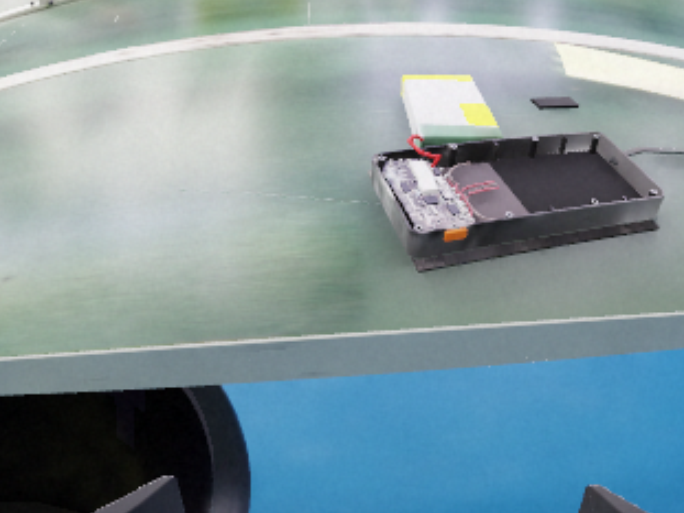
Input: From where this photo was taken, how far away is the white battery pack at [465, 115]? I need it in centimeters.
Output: Somewhere near 37 centimeters.
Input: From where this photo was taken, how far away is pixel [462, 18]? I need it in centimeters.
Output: 63 centimeters or so.
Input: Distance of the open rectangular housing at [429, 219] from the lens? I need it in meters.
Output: The open rectangular housing at [429, 219] sits about 0.28 meters away.
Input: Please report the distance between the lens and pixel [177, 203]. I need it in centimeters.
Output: Roughly 34 centimeters.
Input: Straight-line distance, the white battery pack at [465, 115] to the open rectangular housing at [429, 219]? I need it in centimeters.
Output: I'd say 12 centimeters.
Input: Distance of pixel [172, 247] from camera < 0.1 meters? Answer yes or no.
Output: no
